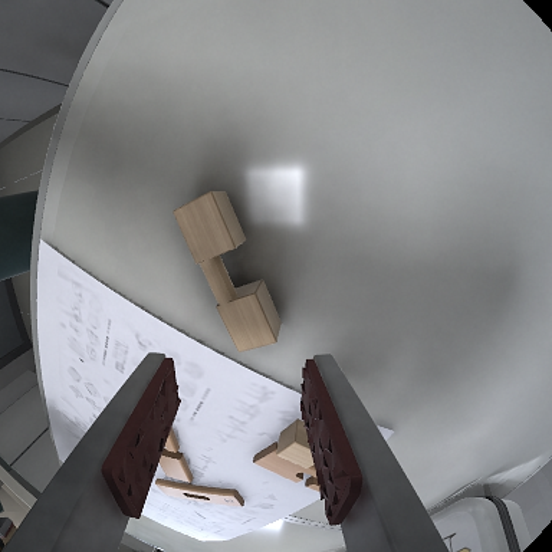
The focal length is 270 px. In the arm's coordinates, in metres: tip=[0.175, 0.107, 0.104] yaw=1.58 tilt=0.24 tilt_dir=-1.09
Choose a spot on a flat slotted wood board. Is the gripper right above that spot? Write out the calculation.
Flat slotted wood board: at (223, 499)
Going straight down, the gripper lands at: (272, 297)
Gap right in the image ≈ -0.036 m
Gap up in the image ≈ -0.210 m
Image right, in the arm's axes = (cos(yaw), sin(yaw)) = (cos(1.58), sin(1.58)) = (-0.009, 1.000)
Image up, in the arm's axes = (-sin(yaw), cos(yaw)) = (-1.000, -0.009)
Move = gap right × image right + gap up × image up = -0.036 × (-0.009, 1.000) + (-0.210) × (-1.000, -0.009) = (0.210, -0.034) m
Target = tip + move = (0.175, 0.107) + (0.210, -0.034) = (0.385, 0.073) m
Length of the move = √(0.210² + (-0.034)²) = 0.213 m
Lined up (within 0.02 m)? 0.213 ≥ 0.02, so no
